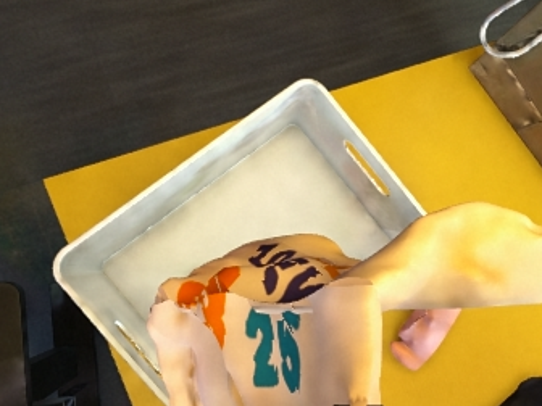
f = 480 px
Camera-to-point (360, 323) range in cm? Roughly is fine. Answer in a sentence. I'd say 20 centimeters.
Compare the depth of the pink cloth seen at (416, 327) and point (273, 398); which is closer to the camera? Answer in a sentence. The closer one is point (273, 398).
Point (76, 99) closer than 100 centimeters to the lens? (Y/N) N
Is point (145, 335) further away from the camera than point (307, 384)? (Y/N) Y
i need the depth for point (118, 239)
[cm] Roughly is fine. Tell me briefly. Somewhere near 68 centimeters.
please estimate depth for point (541, 363)
[cm] Roughly is fine. Answer in a sentence. The depth is 77 centimeters.
